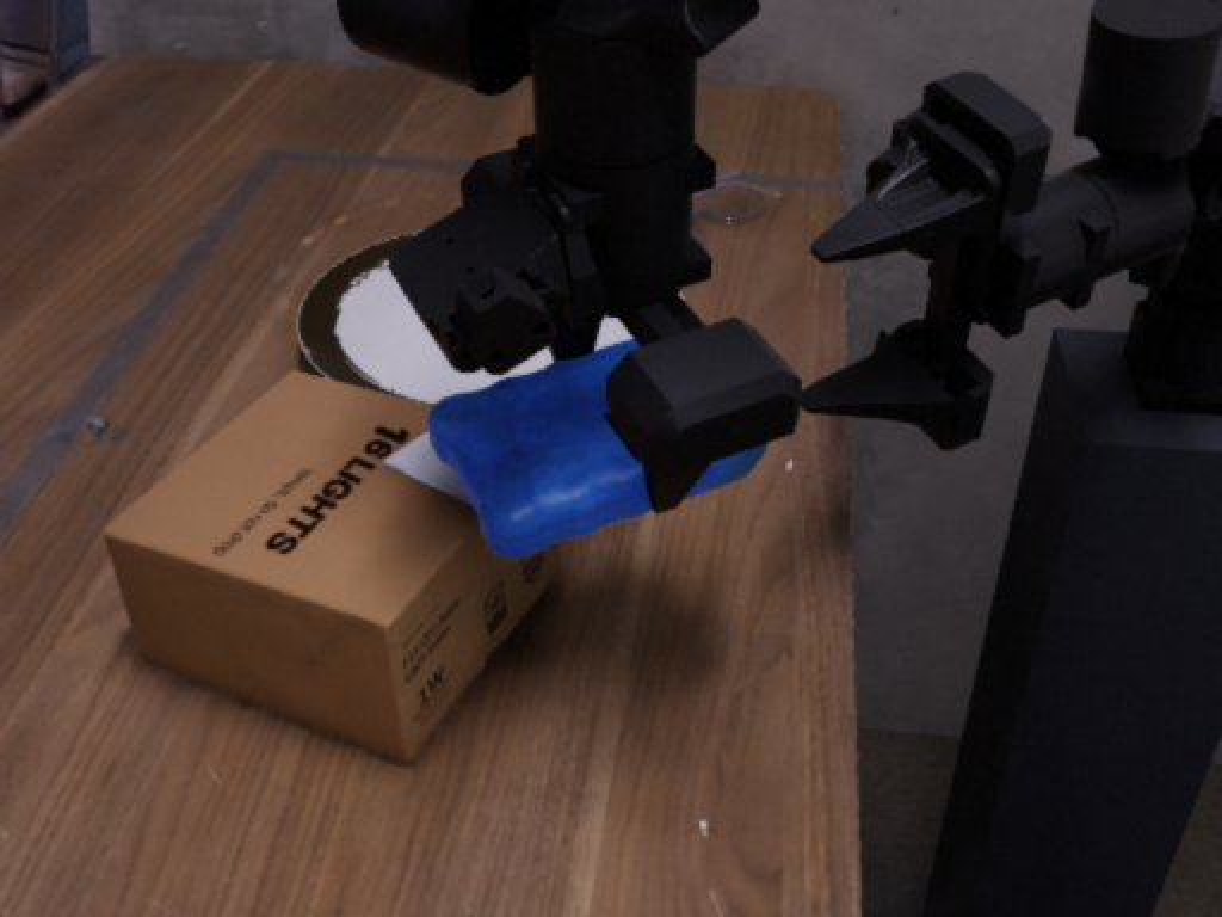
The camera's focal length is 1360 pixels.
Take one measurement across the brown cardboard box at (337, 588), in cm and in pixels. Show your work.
Physical size ≈ 17.8 cm
Endpoints: (203, 444), (450, 710)
Apparent size = √((450 - 203)² + (710 - 444)²) = 363 px
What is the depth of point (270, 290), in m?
0.975
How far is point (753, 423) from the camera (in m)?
0.477
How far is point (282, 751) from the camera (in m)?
0.622
